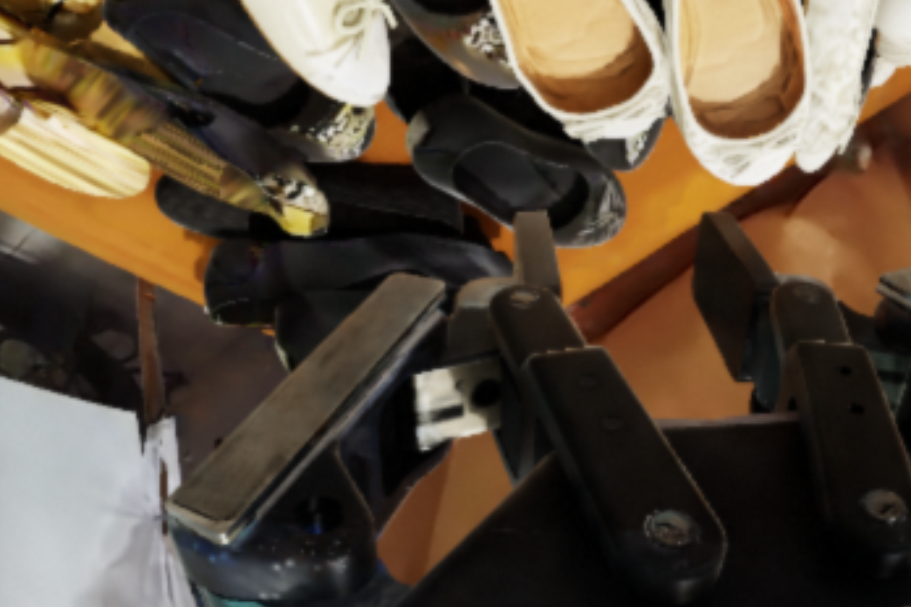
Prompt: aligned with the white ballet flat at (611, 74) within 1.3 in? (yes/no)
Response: No.

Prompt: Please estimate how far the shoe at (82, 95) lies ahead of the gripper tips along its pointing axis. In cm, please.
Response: 25.5 cm or so.

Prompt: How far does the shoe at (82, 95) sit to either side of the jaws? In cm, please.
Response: I'd say 26.8 cm left.

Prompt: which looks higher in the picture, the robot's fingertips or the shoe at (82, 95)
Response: The shoe at (82, 95) is higher in the picture.

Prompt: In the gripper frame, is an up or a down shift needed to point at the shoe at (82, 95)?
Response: Move the gripper down.

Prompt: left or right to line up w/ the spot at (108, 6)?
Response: From what I can see, left.

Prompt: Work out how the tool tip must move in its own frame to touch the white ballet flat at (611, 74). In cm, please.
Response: Move 5.0 cm right, 2.6 cm down and 30.1 cm forward.

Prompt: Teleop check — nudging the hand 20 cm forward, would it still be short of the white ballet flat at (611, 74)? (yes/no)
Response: Yes.

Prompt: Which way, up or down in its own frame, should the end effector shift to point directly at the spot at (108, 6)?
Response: For pointing at the spot at (108, 6), the required vertical shift in the end effector's frame is up.

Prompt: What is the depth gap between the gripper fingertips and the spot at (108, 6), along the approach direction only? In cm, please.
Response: 20.5 cm.

